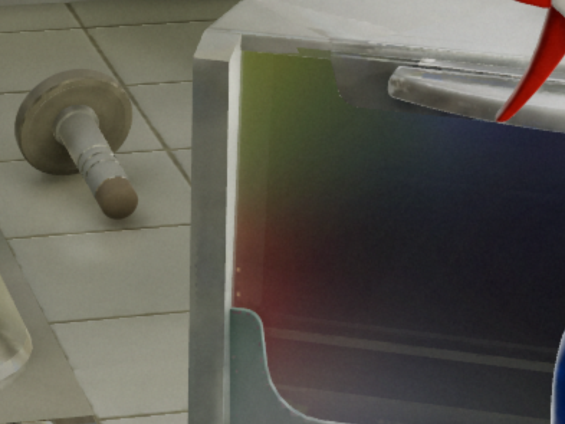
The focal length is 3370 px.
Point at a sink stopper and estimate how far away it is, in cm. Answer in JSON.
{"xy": [63, 143], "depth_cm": 165.2}
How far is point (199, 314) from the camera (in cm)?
127.1
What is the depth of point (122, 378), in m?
1.43
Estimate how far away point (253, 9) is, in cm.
126.4
